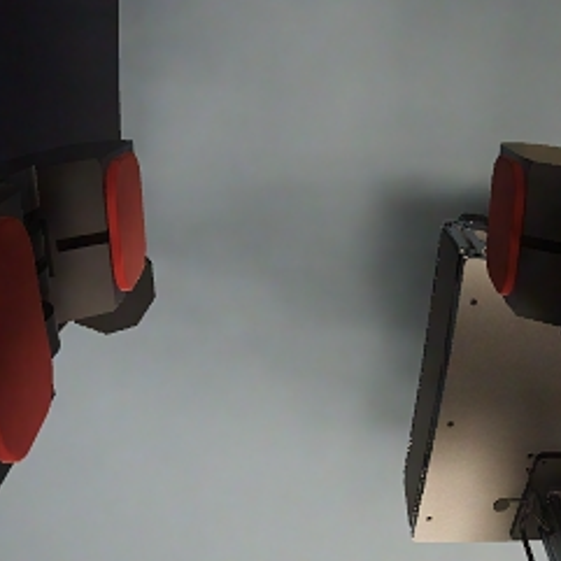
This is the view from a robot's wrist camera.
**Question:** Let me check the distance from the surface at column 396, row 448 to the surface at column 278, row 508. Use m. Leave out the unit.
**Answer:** 0.36

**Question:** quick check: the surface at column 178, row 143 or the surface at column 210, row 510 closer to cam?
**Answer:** surface at column 178, row 143

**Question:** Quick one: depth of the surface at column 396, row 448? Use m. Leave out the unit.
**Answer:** 1.32

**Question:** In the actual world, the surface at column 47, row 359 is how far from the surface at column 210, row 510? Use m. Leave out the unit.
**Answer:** 1.50

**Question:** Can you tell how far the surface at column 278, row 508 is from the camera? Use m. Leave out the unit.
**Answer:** 1.43

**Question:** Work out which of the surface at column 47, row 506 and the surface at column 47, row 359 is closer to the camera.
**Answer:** surface at column 47, row 359

